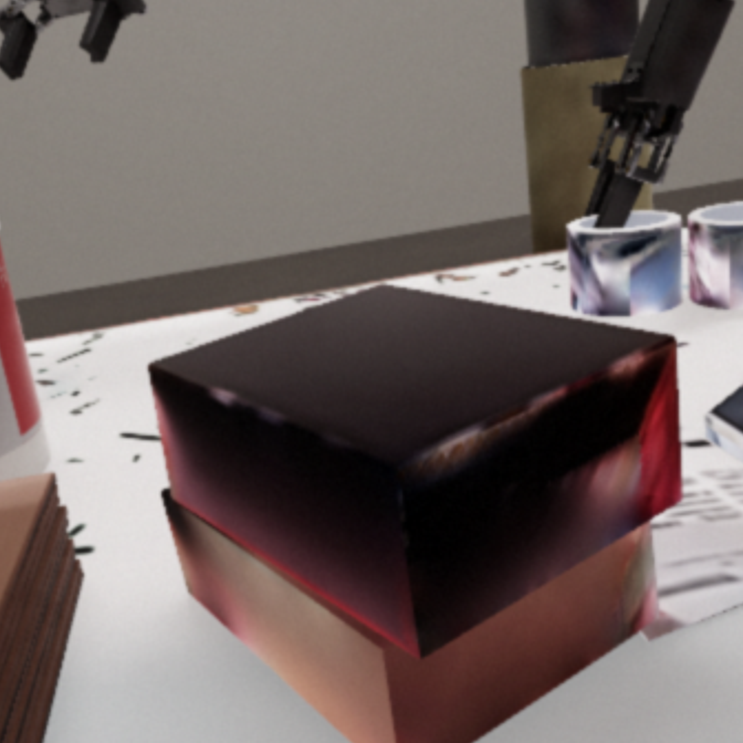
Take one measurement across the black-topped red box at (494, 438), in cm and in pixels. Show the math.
True span ≈ 20.1 cm
Endpoints: (223, 531), (678, 376)
Span in the image = √((678 − 223)² + (531 − 376)²) = 481 px
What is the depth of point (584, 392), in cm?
33.1
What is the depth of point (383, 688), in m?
0.323
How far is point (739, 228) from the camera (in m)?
0.774
